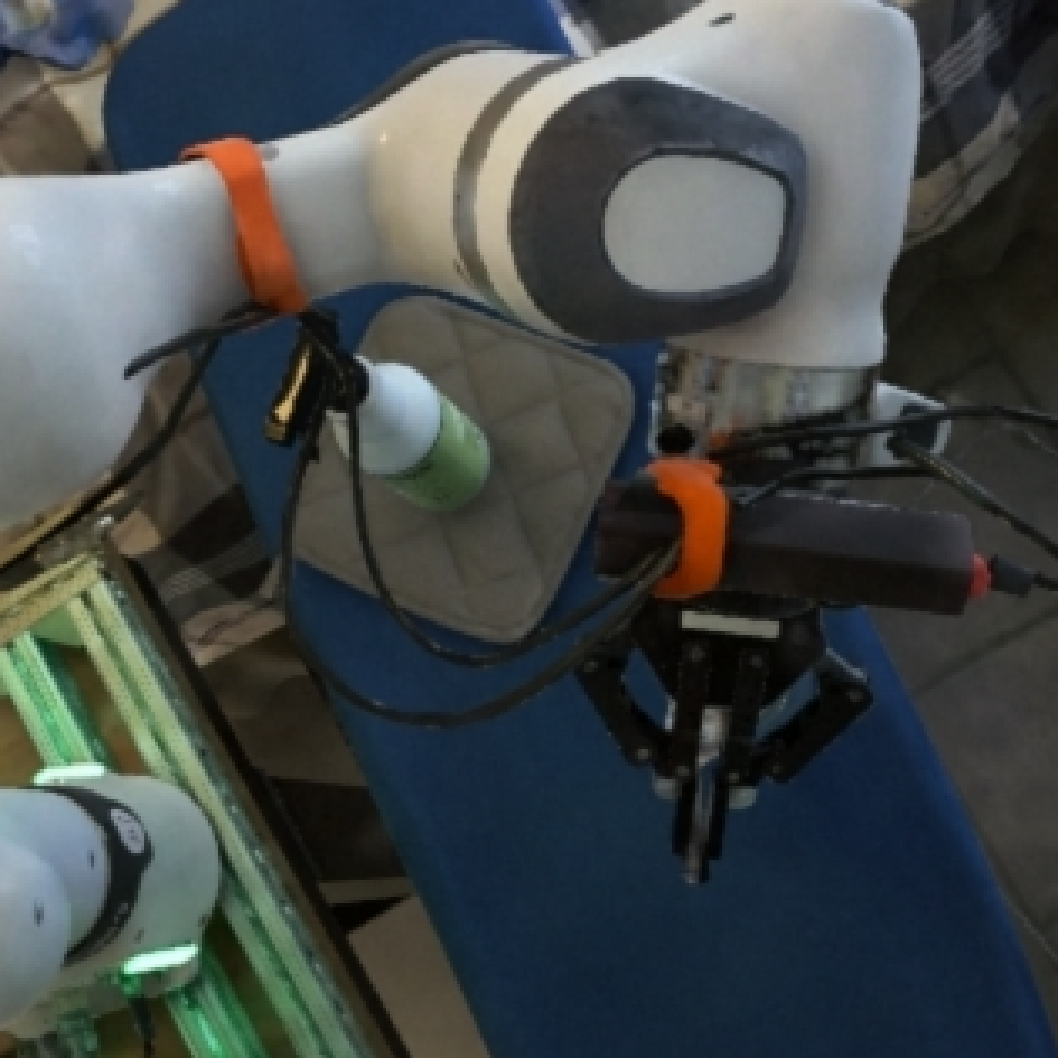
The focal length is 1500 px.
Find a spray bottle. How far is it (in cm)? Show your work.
Position in the image: (448, 451)
Edges: (373, 475), (443, 396)
Apparent size = √((443 - 373)² + (475 - 396)²) = 106 px
Actual size ≈ 6.5 cm
Distance from the camera = focal length × actual size / apparent size = 1500 × 6.5 / 106 = 92.0 cm
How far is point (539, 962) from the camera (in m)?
0.995
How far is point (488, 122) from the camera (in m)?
0.517
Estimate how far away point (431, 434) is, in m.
0.916
